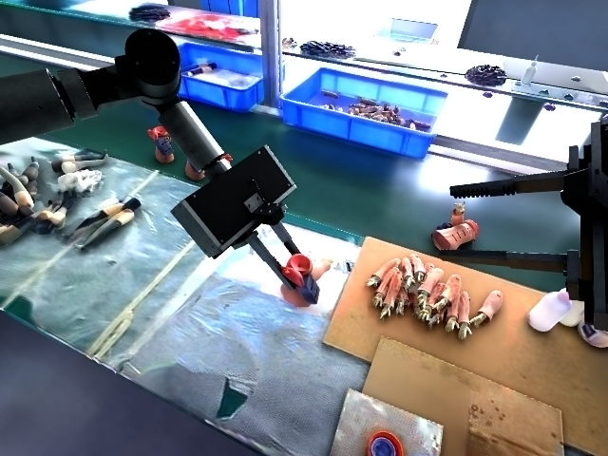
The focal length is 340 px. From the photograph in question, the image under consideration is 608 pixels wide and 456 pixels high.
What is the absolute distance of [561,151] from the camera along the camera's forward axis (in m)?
0.936

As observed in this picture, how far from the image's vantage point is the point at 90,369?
3.919 ft

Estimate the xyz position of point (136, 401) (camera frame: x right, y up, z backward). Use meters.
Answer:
(-0.550, -0.569, -1.123)

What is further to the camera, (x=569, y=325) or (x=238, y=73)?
(x=238, y=73)

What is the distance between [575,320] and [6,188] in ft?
3.422

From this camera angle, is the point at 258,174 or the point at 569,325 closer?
the point at 258,174

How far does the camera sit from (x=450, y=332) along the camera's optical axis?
510mm

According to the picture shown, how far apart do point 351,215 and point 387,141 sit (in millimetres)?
272

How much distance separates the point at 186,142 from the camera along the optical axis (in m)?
0.433

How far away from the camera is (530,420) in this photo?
422 mm

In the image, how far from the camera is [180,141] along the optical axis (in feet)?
1.427

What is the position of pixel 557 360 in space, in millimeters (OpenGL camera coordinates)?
(357, -187, -482)

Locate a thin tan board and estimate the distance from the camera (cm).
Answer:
(442, 391), 44.4 cm

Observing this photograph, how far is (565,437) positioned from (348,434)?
264 millimetres

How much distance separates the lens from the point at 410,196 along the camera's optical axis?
0.771 m

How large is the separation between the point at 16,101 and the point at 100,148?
0.608m

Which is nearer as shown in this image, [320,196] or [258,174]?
[258,174]

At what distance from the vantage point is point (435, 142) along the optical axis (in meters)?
0.941
